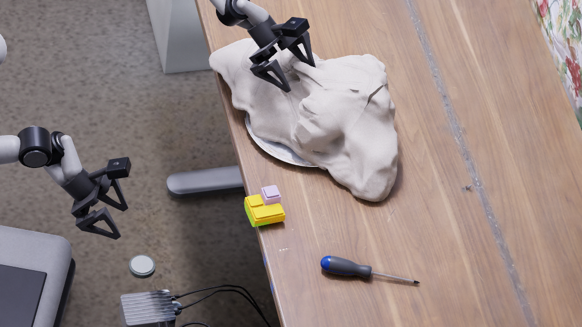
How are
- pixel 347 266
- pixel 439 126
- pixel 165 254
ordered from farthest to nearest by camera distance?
pixel 165 254
pixel 439 126
pixel 347 266

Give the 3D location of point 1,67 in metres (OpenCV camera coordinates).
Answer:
(-0.758, -0.253, 5.738)

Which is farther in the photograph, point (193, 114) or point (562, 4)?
point (193, 114)

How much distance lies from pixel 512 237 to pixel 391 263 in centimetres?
26.3

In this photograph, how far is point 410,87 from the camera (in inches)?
182.41

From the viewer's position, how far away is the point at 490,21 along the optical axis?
479.3cm

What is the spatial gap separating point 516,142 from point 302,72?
0.49 meters

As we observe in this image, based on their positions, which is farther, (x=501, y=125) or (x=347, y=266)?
(x=501, y=125)

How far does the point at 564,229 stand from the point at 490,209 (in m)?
0.15

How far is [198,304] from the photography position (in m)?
5.29

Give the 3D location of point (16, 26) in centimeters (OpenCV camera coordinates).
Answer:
(-73.2, -36.5, 584.1)

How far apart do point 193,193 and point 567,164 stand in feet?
4.11

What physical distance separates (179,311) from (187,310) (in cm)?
41.4

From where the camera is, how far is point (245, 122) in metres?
4.49

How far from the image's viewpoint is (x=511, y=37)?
4768 millimetres

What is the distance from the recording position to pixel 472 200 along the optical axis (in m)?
4.44

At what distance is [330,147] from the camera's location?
441.9 centimetres

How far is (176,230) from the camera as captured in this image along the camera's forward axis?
17.832ft

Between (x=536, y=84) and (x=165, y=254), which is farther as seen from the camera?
(x=165, y=254)

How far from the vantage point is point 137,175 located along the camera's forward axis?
18.178 feet

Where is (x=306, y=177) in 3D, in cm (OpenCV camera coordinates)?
(3.1, 2.9, 443.2)

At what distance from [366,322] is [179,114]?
5.285 feet

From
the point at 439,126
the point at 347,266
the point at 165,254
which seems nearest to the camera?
the point at 347,266
